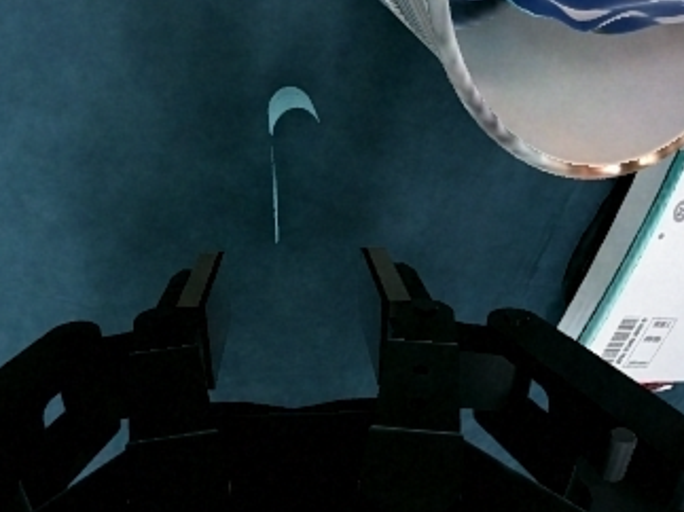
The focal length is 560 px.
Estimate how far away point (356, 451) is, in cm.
7.7
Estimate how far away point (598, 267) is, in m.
0.207
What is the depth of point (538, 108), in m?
0.110
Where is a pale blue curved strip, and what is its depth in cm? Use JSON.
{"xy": [278, 102], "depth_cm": 15.3}
